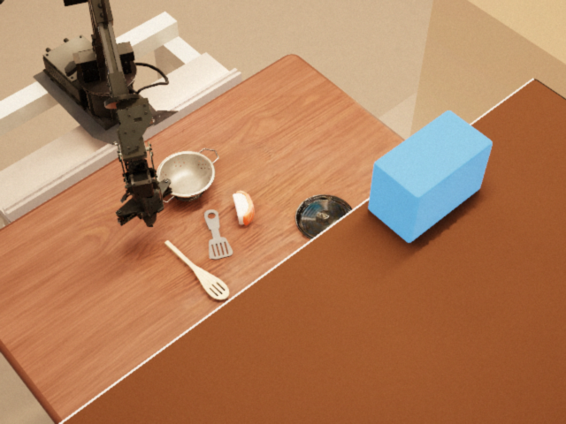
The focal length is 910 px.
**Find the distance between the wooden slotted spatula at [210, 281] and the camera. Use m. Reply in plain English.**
The wooden slotted spatula at [210, 281] sits about 1.42 metres away.

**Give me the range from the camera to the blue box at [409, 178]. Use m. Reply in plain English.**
1.28 metres from the camera.

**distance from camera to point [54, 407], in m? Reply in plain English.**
About 1.29 metres.

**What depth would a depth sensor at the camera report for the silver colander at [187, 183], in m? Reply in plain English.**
1.53 metres.

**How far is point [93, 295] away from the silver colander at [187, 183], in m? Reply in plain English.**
Somewhere around 0.25 metres.

